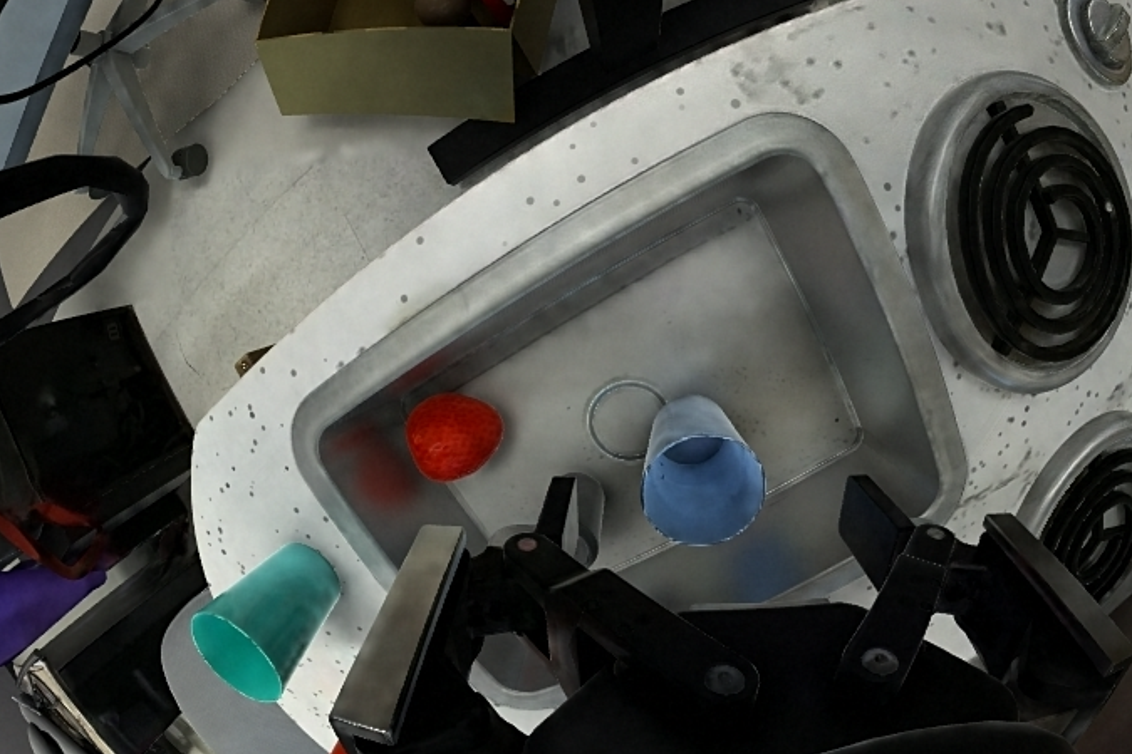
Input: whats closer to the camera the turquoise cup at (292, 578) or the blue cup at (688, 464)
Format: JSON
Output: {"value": "turquoise cup"}
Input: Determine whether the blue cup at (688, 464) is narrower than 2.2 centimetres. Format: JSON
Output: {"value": false}
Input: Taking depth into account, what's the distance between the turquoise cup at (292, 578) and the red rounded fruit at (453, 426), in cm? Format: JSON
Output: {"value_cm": 10.1}
